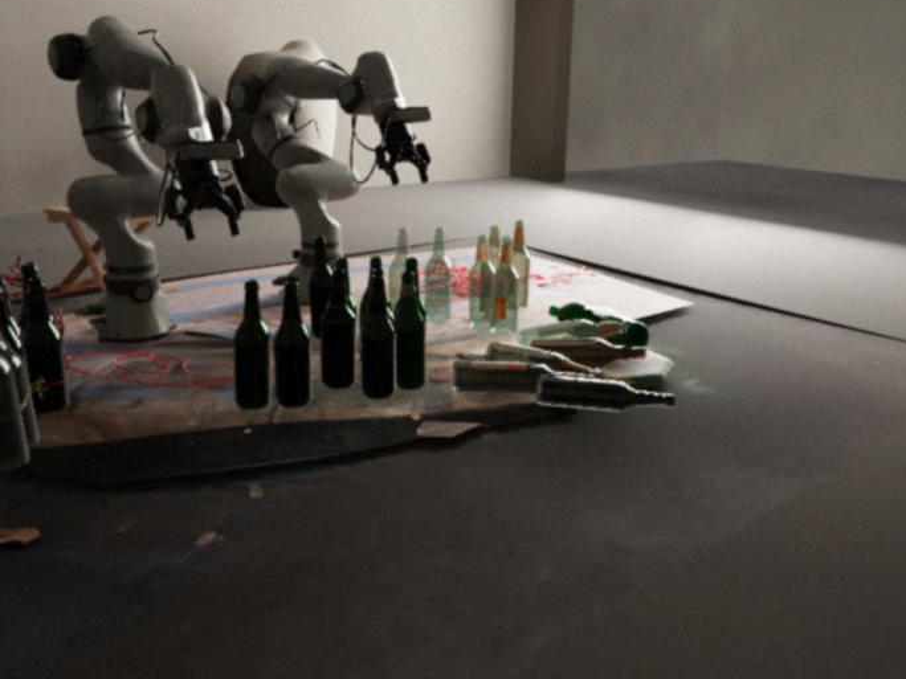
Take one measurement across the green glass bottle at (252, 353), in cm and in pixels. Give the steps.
Real size ≈ 26.3 cm
Edges: (252, 279), (252, 410)
Size in the image = 410 − 279 = 131 px
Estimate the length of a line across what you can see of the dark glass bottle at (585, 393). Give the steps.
Real size ≈ 27.9 cm
Edges: (536, 389), (674, 401)
Size in the image = √((674 − 536)² + (401 − 389)²) = 139 px
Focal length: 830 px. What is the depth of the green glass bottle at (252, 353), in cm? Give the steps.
Distance = focal length × real size / size in the image = 830 × 26.3 / 131 = 166.6 cm
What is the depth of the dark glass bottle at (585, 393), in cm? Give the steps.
Distance = focal length × real size / size in the image = 830 × 27.9 / 139 = 166.6 cm
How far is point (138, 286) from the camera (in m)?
1.994
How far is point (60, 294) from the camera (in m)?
2.409
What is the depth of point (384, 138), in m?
2.102
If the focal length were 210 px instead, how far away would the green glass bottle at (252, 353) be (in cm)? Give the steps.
Distance = focal length × real size / size in the image = 210 × 26.3 / 131 = 42.2 cm
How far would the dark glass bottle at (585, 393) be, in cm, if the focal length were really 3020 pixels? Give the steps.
Distance = focal length × real size / size in the image = 3020 × 27.9 / 139 = 606.2 cm
